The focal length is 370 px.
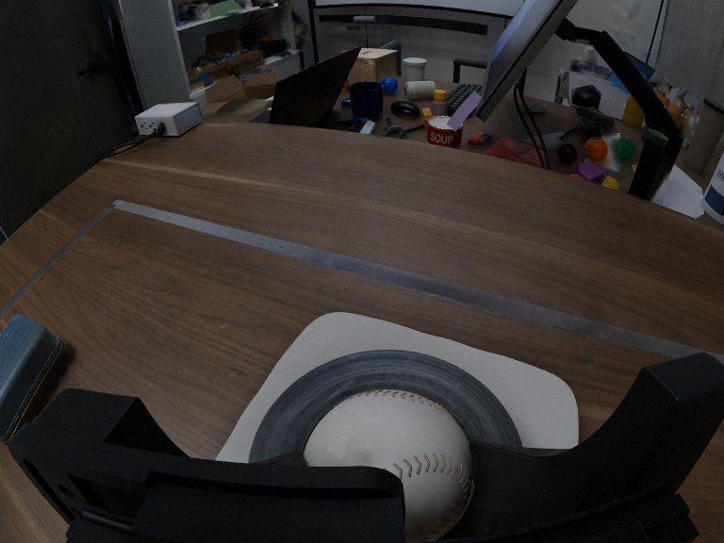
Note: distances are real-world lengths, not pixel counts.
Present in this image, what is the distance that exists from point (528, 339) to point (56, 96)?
1.98m

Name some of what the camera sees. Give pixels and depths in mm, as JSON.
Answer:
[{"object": "white power outlet box", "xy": [160, 118], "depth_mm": 585}, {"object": "laptop", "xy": [310, 89], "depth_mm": 676}, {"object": "blue box", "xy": [35, 403], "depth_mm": 222}, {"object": "tumbler", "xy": [710, 139], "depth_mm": 616}, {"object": "dark blue mug", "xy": [368, 108], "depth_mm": 821}]

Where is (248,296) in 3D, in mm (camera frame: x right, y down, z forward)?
(-102, 22, 318)

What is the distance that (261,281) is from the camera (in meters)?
0.33

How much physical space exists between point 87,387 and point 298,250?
244mm

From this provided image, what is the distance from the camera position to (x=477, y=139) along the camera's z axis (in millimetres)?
741

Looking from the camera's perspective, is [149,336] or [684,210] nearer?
[149,336]

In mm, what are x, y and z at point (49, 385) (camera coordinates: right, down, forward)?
(-289, 105, 241)

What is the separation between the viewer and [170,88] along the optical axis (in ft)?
4.94

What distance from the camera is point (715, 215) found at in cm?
54.8

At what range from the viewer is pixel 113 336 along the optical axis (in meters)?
0.29

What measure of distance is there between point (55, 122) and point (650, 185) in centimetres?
210.6

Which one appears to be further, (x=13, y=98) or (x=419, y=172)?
(x=13, y=98)

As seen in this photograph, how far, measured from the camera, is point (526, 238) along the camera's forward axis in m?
0.35

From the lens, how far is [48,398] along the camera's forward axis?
0.781 ft

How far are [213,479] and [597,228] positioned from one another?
44.2 centimetres

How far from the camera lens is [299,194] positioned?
0.43 m
